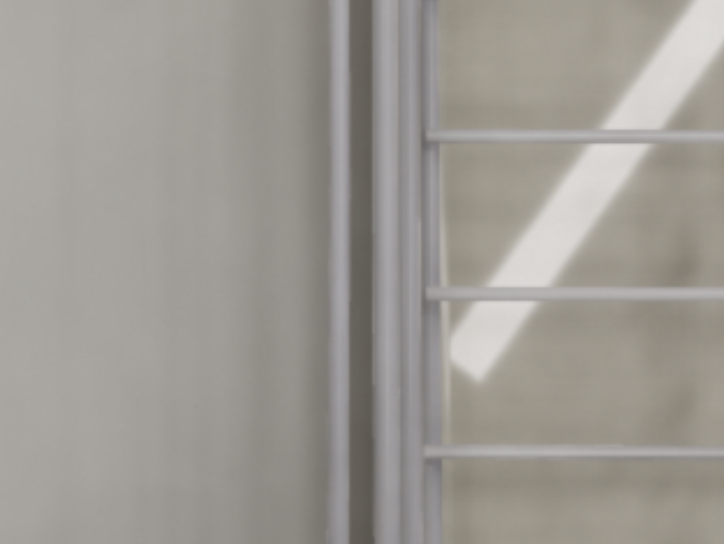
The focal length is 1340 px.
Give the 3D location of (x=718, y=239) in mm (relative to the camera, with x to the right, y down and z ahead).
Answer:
(78, -7, 289)

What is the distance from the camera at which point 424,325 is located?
24.8cm

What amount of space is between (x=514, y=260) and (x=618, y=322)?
2.6 cm

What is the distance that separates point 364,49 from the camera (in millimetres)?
309

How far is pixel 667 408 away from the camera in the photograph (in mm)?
284

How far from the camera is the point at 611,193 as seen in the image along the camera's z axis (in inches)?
11.41

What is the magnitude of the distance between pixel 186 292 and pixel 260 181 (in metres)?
0.03

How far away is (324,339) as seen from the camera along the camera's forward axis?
0.30m

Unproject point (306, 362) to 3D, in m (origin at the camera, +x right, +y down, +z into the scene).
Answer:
(-0.012, 0.020, 0.301)

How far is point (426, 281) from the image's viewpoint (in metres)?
0.25

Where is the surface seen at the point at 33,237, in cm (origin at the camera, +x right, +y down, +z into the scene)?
(-7.3, -0.8, 30.4)

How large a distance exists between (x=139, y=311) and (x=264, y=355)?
1.16 inches

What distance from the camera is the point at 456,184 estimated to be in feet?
0.95

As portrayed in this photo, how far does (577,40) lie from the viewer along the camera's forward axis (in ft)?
0.96

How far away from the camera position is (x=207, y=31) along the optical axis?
310mm
